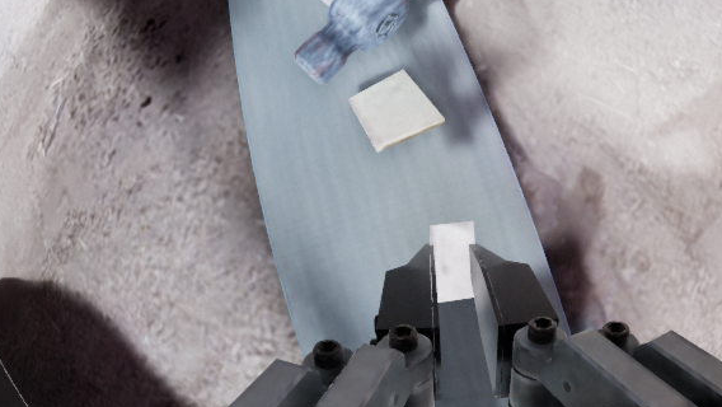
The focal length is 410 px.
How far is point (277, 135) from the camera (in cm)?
21.7
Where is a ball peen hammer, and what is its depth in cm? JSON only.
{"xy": [361, 22], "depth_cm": 19.9}
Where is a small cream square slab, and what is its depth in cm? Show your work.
Pixel: (384, 112)
Opposite edges: (363, 128), (425, 95)
Size in pixels = sqrt((425 - 363)**2 + (128 - 95)**2) = 70 px
Actual size ~ 3.7 cm
Depth = focal length * actual size / size in pixels = 410 * 3.7 / 70 = 21.7 cm
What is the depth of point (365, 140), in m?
0.214
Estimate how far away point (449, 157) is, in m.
0.210
